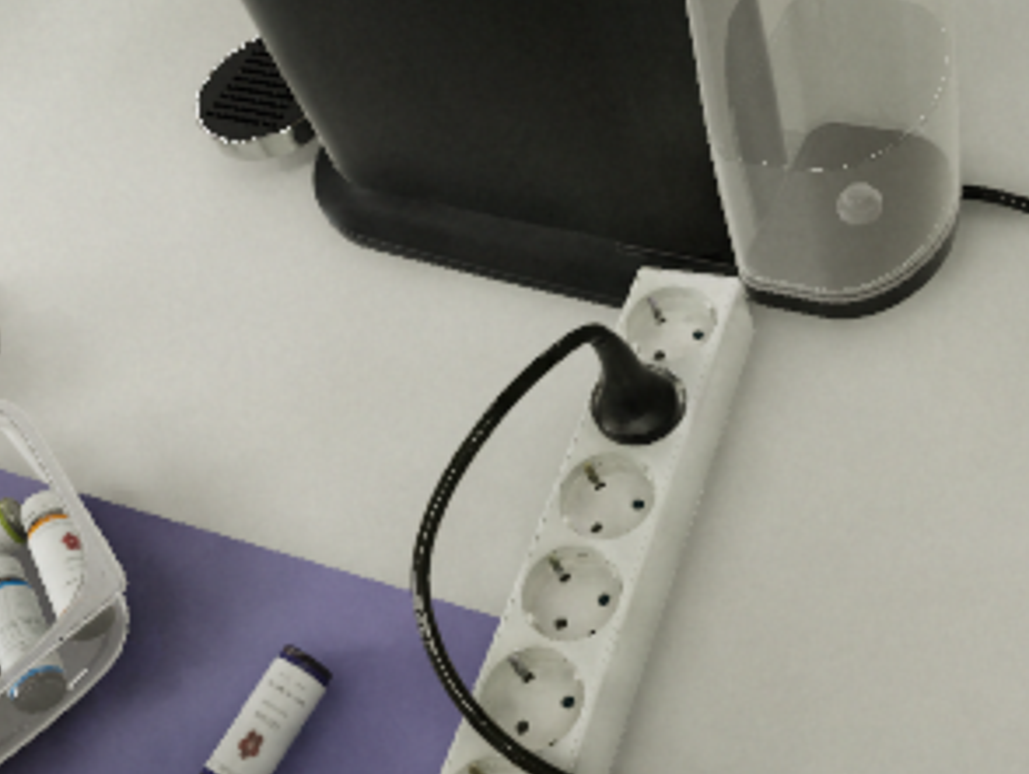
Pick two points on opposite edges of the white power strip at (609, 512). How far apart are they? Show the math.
Physical span ≈ 5.7 cm
Opposite edges: (553, 493), (685, 538)
Span in pixels = √((685 − 553)² + (538 − 493)²) = 139 px
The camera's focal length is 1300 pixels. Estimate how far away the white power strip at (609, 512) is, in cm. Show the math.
Distance from the camera = focal length × physical span / span in pixels = 1300 × 5.7 / 139 = 53.3 cm
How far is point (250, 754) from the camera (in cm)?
50.4
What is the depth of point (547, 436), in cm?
57.8
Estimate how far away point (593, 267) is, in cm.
61.6
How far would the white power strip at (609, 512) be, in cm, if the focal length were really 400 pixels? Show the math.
Distance from the camera = focal length × physical span / span in pixels = 400 × 5.7 / 139 = 16.4 cm
